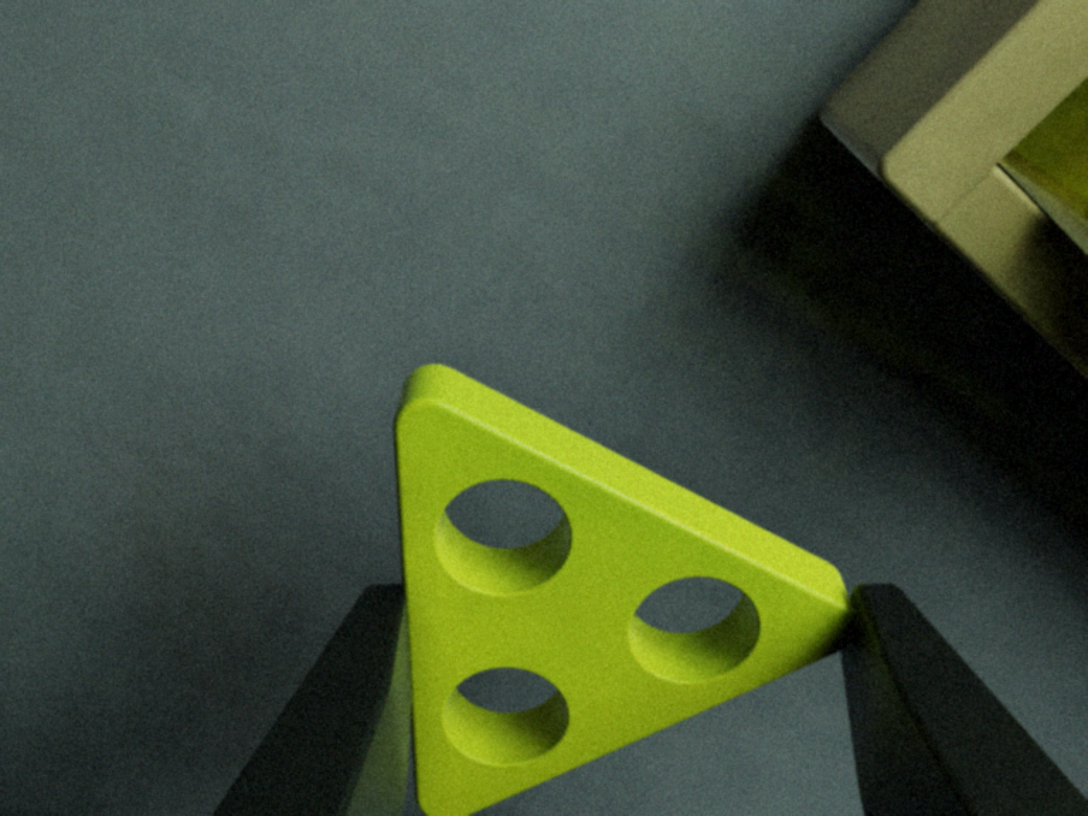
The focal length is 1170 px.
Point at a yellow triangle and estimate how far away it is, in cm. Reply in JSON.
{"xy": [451, 592], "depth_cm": 11.4}
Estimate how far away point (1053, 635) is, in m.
0.181
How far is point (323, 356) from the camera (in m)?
0.159
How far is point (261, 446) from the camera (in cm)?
16.5
